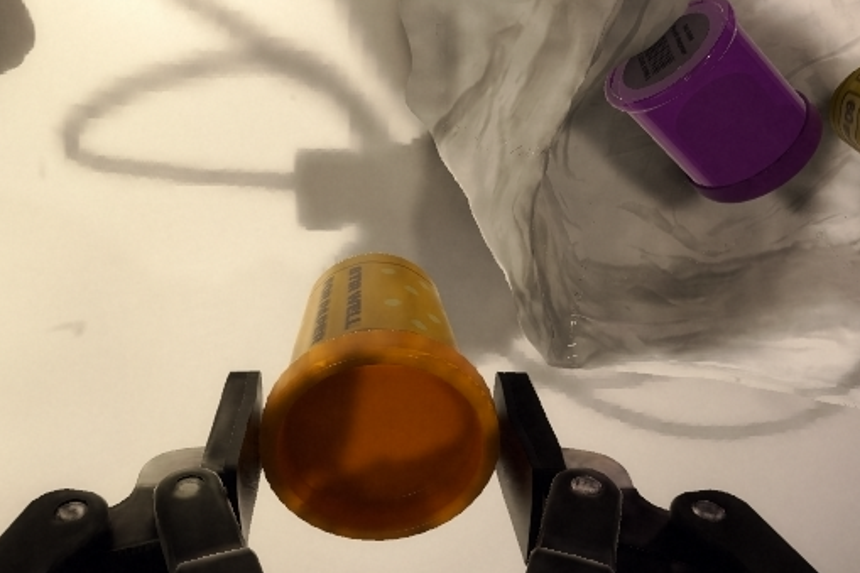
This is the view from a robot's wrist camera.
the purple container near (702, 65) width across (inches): 2
